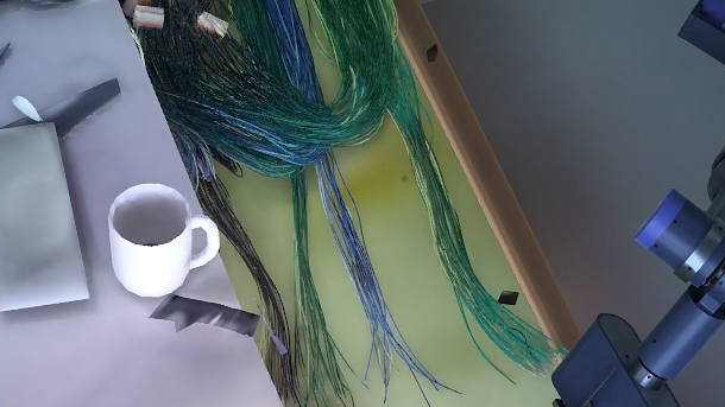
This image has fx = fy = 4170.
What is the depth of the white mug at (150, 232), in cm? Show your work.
Physical span ≈ 9.6 cm
Edge pixels: (118, 195), (186, 274)
Span in pixels = √((186 − 118)² + (274 − 195)²) = 104 px
Depth = focal length × physical span ÷ span in pixels = 4170 × 9.6 ÷ 104 = 384.9 cm
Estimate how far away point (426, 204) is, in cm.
430.9
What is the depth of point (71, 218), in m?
3.82
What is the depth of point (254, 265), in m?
4.26
